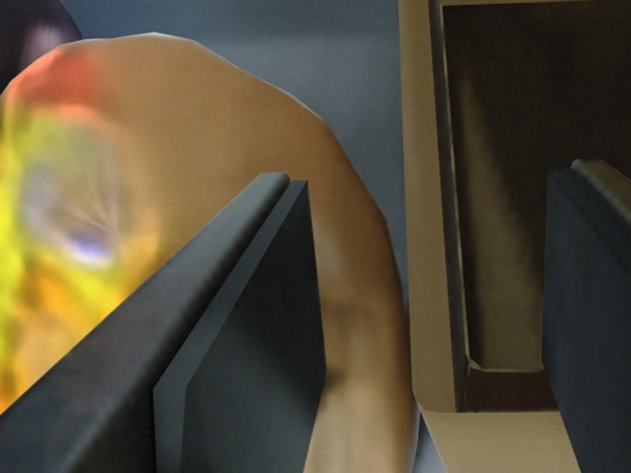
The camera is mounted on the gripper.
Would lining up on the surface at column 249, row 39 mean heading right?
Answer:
no
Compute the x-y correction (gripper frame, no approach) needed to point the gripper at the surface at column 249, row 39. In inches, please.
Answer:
2.3 inches to the left, 0.9 inches up
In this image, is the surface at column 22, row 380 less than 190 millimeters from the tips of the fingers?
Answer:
yes
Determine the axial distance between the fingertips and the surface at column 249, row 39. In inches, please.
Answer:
roughly 6.1 inches
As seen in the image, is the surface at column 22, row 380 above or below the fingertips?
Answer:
below
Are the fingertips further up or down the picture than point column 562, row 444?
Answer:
up
